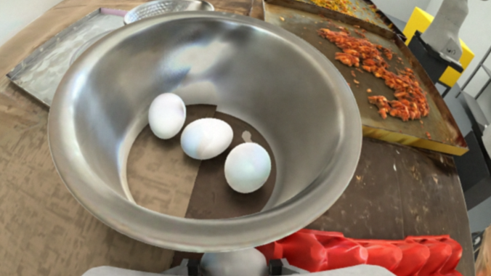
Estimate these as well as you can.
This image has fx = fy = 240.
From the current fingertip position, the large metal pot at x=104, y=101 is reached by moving 12.6 cm to the left, 14.7 cm up and 1.6 cm forward.
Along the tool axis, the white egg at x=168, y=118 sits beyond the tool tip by 6.3 cm.
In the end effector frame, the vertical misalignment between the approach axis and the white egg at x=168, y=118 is 13.6 cm up.
